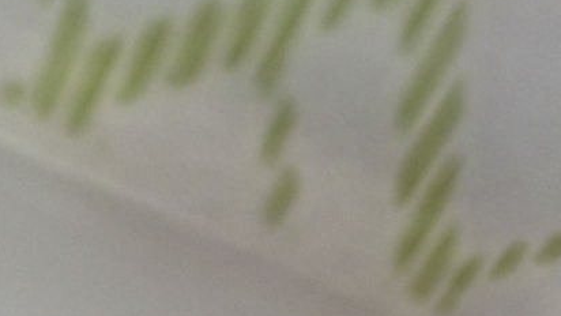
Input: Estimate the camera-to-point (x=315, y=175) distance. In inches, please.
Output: 3.9 inches
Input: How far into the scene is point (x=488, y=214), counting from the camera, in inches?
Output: 4.0 inches
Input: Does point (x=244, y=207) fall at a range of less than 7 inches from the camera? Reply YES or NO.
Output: YES
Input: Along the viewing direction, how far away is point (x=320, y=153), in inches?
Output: 3.9 inches
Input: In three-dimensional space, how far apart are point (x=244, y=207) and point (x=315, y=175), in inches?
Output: 0.3 inches
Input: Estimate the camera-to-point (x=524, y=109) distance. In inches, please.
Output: 3.8 inches
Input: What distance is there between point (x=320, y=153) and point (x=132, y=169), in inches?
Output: 0.7 inches
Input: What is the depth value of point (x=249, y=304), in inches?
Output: 4.3 inches
